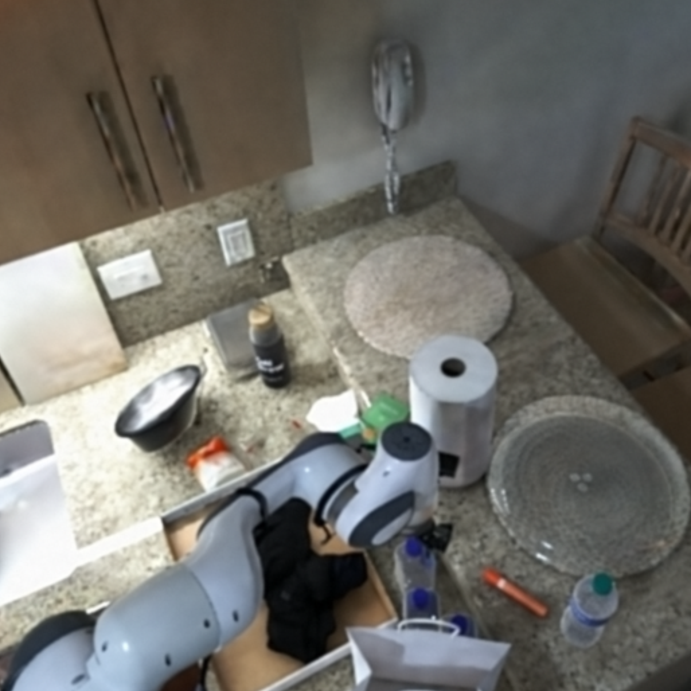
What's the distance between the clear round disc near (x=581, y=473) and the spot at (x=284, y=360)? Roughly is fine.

About 0.7m.

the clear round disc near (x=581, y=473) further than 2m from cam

No.

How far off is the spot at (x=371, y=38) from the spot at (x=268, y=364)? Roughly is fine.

About 0.7m.

